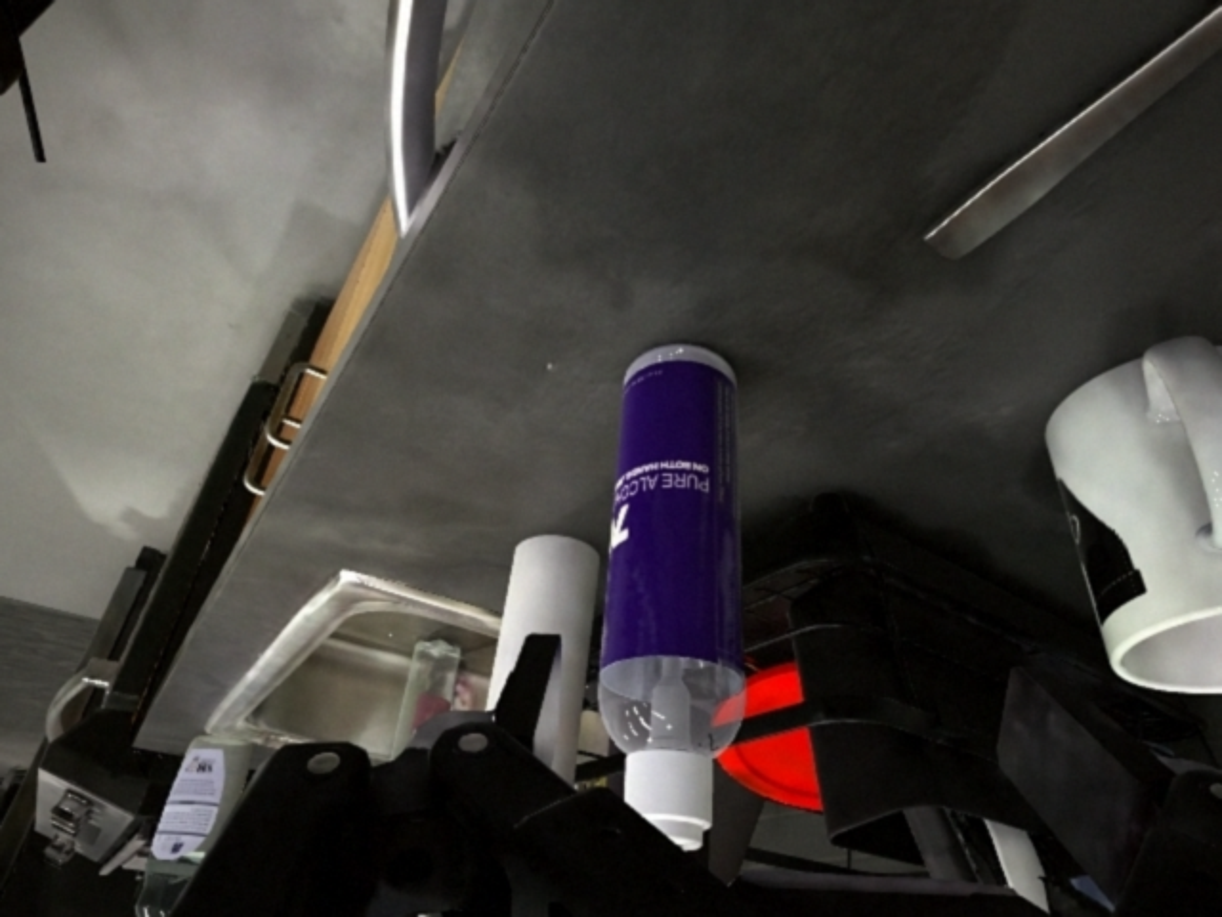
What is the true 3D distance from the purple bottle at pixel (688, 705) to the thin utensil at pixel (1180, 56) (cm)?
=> 22.0 cm
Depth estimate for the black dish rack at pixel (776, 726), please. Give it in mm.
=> Around 312 mm.
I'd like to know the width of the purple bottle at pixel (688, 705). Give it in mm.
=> Around 45 mm across.
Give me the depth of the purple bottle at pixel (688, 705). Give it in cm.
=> The depth is 22.7 cm.
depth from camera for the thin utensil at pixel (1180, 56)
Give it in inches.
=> It's roughly 7.9 in from the lens.
